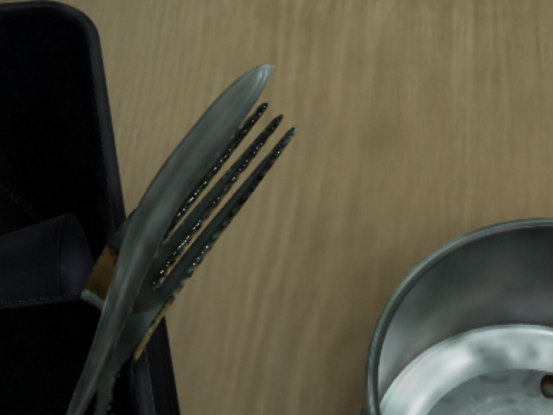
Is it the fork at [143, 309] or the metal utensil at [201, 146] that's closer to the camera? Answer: metal utensil
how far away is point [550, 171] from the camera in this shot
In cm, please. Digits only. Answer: 44.6
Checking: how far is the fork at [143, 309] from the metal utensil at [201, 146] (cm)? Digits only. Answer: 4.9
